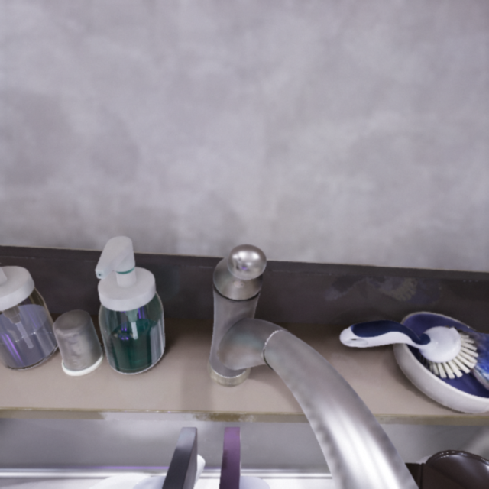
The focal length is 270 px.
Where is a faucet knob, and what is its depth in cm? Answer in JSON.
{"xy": [238, 267], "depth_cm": 17.7}
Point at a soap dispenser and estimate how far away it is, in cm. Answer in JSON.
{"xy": [140, 345], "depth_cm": 31.2}
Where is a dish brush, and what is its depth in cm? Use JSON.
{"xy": [379, 333], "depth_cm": 35.2}
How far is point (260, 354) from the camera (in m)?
0.205
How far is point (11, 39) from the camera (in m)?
0.244
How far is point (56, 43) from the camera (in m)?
0.247
